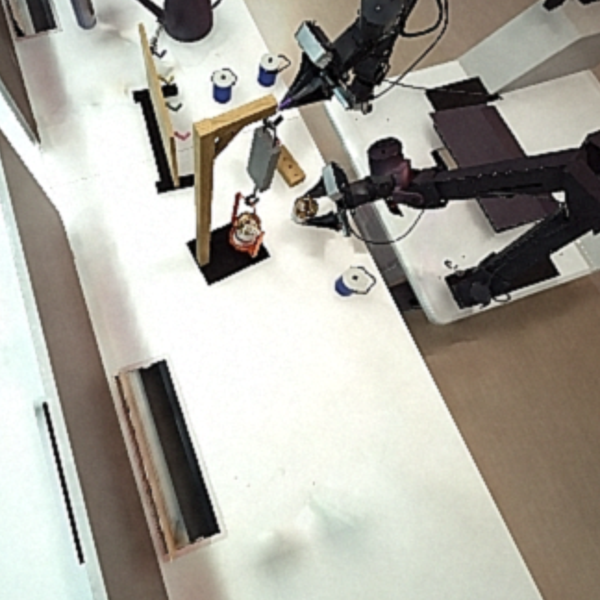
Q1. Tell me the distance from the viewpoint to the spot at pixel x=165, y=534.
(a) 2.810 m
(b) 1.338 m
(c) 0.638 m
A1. (c)

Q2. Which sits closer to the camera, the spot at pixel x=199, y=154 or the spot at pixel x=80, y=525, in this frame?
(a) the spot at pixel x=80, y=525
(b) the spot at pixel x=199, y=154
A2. (a)

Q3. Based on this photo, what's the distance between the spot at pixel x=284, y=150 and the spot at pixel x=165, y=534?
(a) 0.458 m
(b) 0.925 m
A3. (b)

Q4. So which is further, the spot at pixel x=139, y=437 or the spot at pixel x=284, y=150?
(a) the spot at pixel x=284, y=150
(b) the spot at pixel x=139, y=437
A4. (a)

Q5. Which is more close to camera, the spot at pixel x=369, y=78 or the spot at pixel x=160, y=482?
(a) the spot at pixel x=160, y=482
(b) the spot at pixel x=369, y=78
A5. (a)

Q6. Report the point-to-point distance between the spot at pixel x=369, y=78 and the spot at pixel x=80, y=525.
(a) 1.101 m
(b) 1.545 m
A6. (a)

